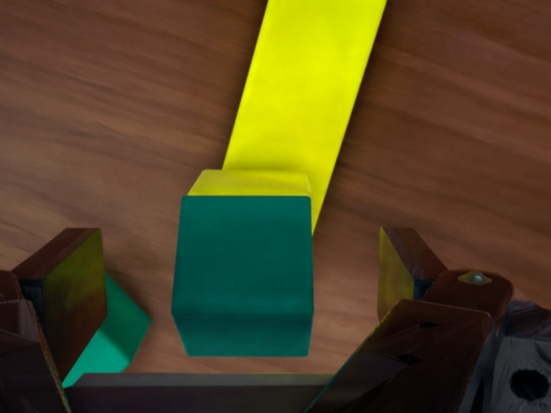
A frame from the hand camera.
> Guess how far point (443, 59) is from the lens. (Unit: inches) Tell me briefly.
7.1in from the camera.
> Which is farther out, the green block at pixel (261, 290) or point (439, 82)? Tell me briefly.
Point (439, 82).
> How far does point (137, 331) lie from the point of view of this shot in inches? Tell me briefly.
The camera is 7.3in from point (137, 331).
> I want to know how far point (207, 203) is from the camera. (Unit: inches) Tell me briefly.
Point (207, 203) sits about 5.6in away.
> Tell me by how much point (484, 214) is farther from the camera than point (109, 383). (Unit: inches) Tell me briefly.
Point (484, 214) is 4.7in farther back.
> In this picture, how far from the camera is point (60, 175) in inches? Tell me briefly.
Around 7.5in.
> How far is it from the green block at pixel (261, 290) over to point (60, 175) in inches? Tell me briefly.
About 3.5in apart.
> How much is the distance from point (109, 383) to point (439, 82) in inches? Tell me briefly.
About 5.5in, straight-line.
